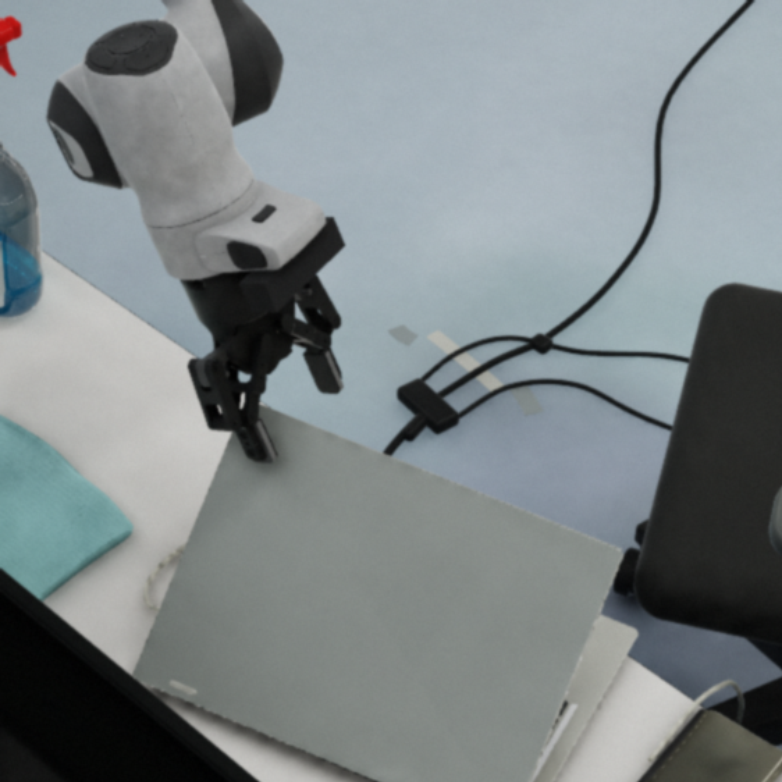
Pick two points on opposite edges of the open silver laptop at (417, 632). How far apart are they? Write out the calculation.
Physical span ≈ 33.9 cm
Edge pixels: (187, 538), (596, 706)
Apparent span = √((596 − 187)² + (706 − 538)²) = 442 px
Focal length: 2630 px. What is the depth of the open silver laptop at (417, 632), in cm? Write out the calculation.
Distance from the camera = focal length × physical span / apparent span = 2630 × 33.9 / 442 = 201.7 cm
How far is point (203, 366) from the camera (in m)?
1.950
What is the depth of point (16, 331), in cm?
228.9
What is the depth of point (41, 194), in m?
3.632
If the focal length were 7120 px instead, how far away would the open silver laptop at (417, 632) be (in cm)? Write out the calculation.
Distance from the camera = focal length × physical span / apparent span = 7120 × 33.9 / 442 = 546.1 cm
